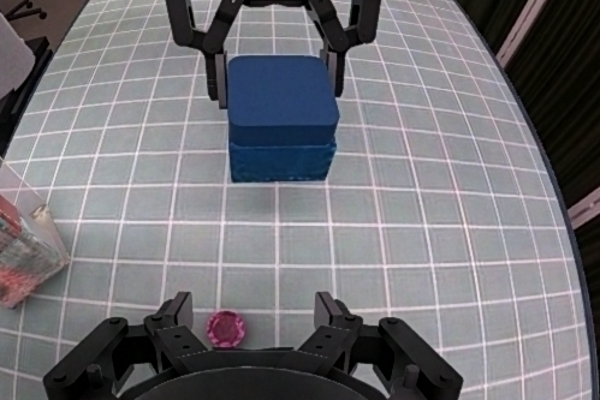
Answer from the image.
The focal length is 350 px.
In the picture from the camera on the wrist, what's the up/down difference between the surface at (532, 352) and the gripper's direction line (centimeters)? Roughly is fine. Just the number. Positive means down. +9
Say how far the tool tip is from the surface at (78, 275). In centimeters, please. Roughly is fine. Just the number. 19
Relative to the gripper, where exactly is the surface at (491, 298): left/right, above/below, ahead/behind (centimeters)? Roughly is fine. Just the number. Positive means right and down and forward. [+23, +3, +8]
Distance of the surface at (532, 352) from the lens (centimeters)? Roughly is fine. Just the number. 25
How far across, left or right, is the surface at (532, 352) from the jaws (centimeters)? Roughly is fine. Just the number. Positive means right. +27
